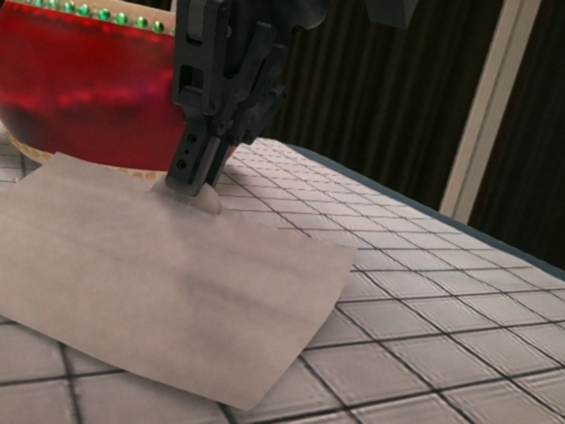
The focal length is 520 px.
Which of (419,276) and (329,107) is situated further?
(329,107)

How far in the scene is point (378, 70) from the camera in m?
0.839

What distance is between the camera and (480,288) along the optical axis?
358 millimetres

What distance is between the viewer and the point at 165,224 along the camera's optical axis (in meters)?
0.293

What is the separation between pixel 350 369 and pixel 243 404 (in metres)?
0.062

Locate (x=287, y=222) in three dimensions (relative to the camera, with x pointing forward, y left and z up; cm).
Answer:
(40.9, -0.4, -0.8)

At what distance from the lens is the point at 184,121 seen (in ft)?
0.980

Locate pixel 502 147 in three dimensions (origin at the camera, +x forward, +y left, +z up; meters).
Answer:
(0.804, -0.338, 0.100)

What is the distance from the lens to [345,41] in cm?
84.2

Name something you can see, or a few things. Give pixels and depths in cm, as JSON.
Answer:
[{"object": "thin rectangular sheet", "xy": [178, 319], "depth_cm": 22.7}]

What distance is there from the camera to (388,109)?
84.8cm

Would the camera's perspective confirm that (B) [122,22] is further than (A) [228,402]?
Yes

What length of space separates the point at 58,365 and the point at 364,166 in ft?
2.433

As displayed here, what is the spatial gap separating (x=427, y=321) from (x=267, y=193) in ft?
0.762

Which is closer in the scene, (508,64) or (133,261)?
(133,261)

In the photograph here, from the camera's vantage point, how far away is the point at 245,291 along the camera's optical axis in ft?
0.835

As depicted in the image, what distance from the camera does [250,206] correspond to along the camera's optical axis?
43.0cm

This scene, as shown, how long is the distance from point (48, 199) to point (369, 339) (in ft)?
0.674
